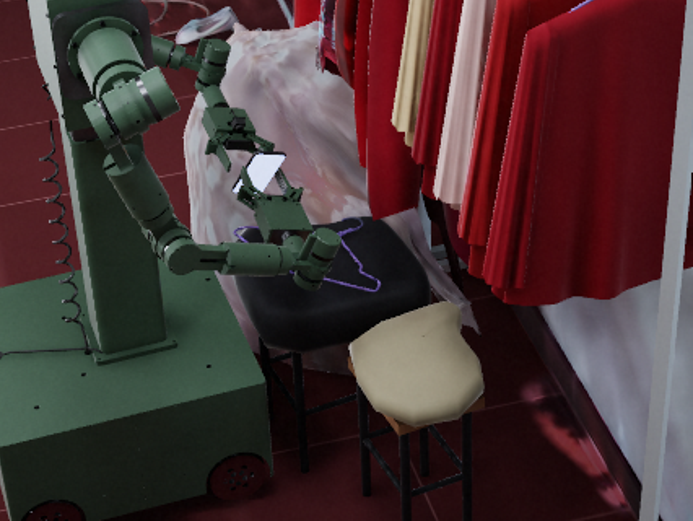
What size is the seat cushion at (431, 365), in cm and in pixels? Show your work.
Real size ≈ 23.9 cm
Endpoints: (362, 390), (473, 351)
Apparent size = sqrt((473 - 362)^2 + (390 - 351)^2) = 118 px
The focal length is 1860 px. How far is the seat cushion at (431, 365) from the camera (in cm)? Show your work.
Distance = focal length * real size / apparent size = 1860 * 23.9 / 118 = 376.7 cm
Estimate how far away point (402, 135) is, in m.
3.700
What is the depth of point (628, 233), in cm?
304.1
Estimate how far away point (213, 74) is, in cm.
414.7
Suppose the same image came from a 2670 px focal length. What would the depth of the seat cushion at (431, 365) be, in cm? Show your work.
Distance = focal length * real size / apparent size = 2670 * 23.9 / 118 = 540.8 cm
